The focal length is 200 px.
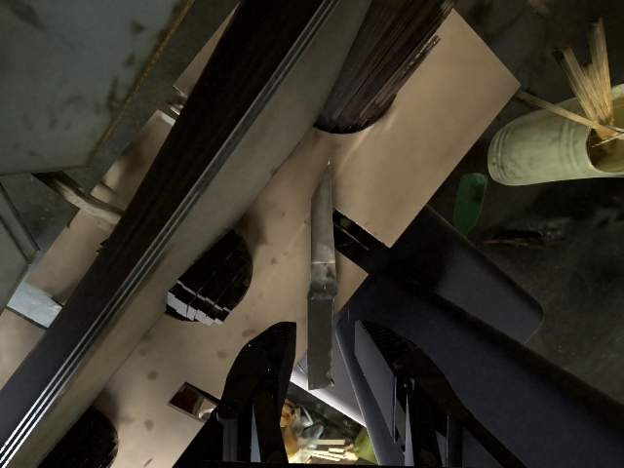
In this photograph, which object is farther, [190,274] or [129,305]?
[190,274]

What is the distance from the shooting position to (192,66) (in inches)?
6.12

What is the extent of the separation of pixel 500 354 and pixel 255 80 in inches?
9.86

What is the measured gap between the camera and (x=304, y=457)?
693mm

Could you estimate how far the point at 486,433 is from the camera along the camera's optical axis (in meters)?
0.062

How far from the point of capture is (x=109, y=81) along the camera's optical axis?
107mm

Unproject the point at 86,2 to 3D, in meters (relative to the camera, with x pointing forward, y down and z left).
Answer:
(0.099, -0.115, 0.112)

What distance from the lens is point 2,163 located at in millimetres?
108

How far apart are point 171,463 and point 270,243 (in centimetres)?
22.6

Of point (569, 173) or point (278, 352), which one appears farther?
point (569, 173)

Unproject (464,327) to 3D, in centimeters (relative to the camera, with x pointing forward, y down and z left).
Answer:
(19.6, 9.2, -15.1)

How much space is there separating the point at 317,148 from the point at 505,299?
51.7 centimetres

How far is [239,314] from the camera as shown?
17.2cm

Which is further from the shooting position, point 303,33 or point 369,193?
point 369,193

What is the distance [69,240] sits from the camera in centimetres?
15.8

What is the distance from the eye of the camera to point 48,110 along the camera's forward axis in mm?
106

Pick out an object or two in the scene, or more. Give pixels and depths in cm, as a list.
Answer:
- cream container (591, 139): 59.4 cm
- dark handled knife (321, 218): 15.9 cm

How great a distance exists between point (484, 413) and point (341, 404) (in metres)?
0.355
